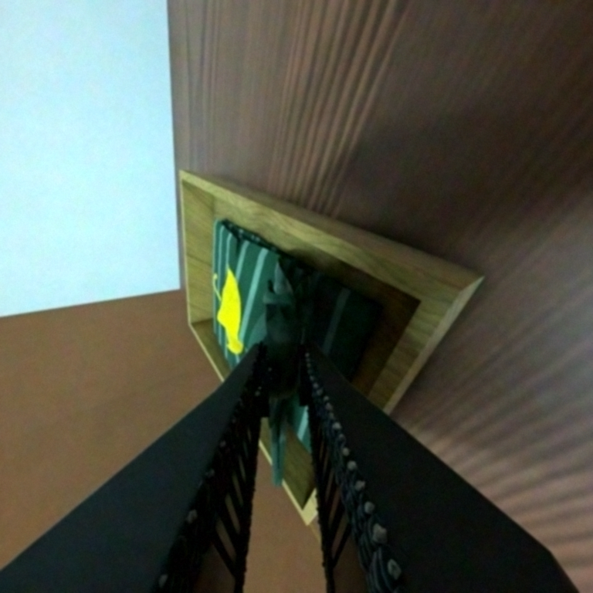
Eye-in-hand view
Comparing the point at (495, 452) with the box at (415, 320), the object at greater depth is the point at (495, 452).
From the viewpoint of this photo, the point at (462, 55) is 82 millimetres away.
The depth of the point at (190, 316) exceeds that of the point at (333, 202) by 180 millimetres.
Of the point at (584, 69) and the point at (205, 203), the more distant from the viewpoint is the point at (205, 203).
The distance separating the box at (415, 320) and the point at (495, 452) is roughly 84 millimetres.
The camera sees the point at (67, 37) at a depth of 238 millimetres.
